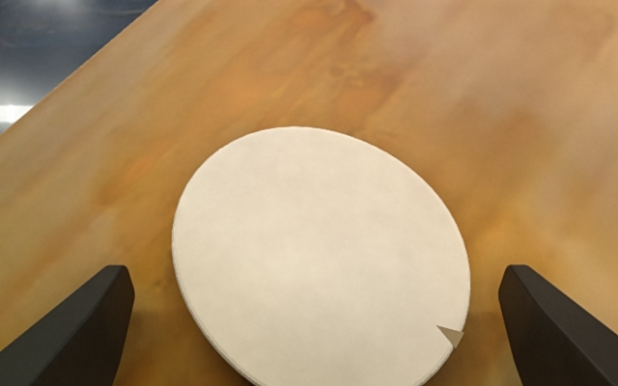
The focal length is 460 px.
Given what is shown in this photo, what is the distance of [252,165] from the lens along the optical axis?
0.341 feet

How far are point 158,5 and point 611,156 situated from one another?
0.140 meters

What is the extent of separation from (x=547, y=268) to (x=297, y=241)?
65 millimetres

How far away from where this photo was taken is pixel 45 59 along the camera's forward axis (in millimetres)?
159

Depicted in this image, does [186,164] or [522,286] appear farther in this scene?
[186,164]

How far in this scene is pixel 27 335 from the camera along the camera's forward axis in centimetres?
8.0

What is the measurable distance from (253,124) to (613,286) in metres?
0.101

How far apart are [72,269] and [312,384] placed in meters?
0.068

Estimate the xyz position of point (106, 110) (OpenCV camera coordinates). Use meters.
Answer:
(-0.057, -0.023, 0.131)

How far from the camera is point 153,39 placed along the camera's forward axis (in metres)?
0.140

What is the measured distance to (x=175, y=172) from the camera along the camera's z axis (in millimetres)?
124

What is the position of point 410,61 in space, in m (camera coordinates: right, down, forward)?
(0.030, -0.039, 0.137)

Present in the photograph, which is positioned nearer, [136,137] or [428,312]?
[428,312]

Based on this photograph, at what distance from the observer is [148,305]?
0.367ft

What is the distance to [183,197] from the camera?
0.101 metres

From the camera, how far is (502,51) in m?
0.139

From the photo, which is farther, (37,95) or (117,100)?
(37,95)
